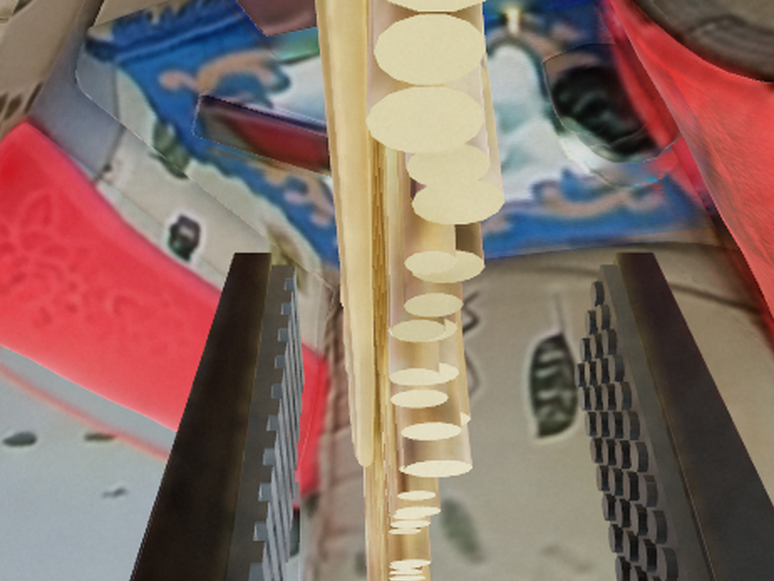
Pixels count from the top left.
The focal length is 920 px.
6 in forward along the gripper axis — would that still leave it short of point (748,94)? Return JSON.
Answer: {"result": true}
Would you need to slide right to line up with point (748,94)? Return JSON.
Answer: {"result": true}
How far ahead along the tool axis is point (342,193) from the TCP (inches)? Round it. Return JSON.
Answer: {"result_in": 2}
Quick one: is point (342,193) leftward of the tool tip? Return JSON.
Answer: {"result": true}
